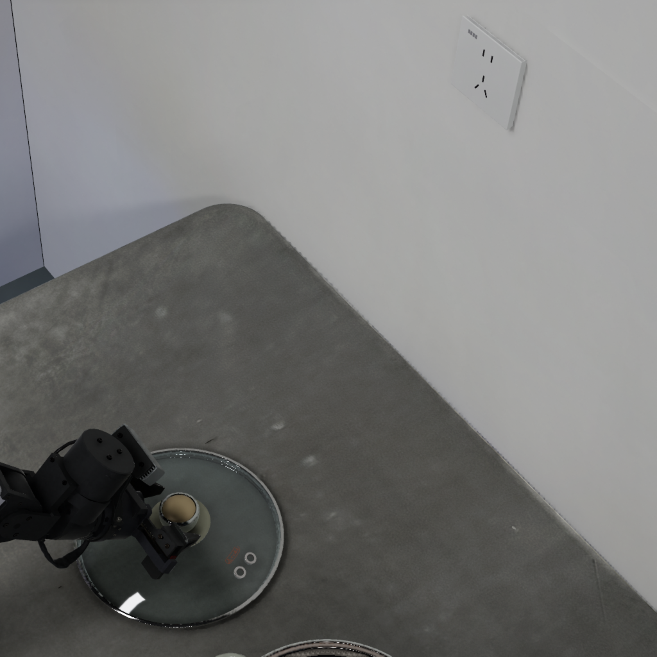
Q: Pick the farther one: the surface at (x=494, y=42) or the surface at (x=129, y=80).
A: surface at (x=129, y=80)
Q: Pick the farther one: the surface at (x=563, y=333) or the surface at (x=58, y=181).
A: surface at (x=58, y=181)
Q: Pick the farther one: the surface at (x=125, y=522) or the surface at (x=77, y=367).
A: surface at (x=77, y=367)
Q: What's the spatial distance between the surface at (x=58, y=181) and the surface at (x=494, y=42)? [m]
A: 1.38
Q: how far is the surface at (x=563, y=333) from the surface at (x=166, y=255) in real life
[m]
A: 0.62
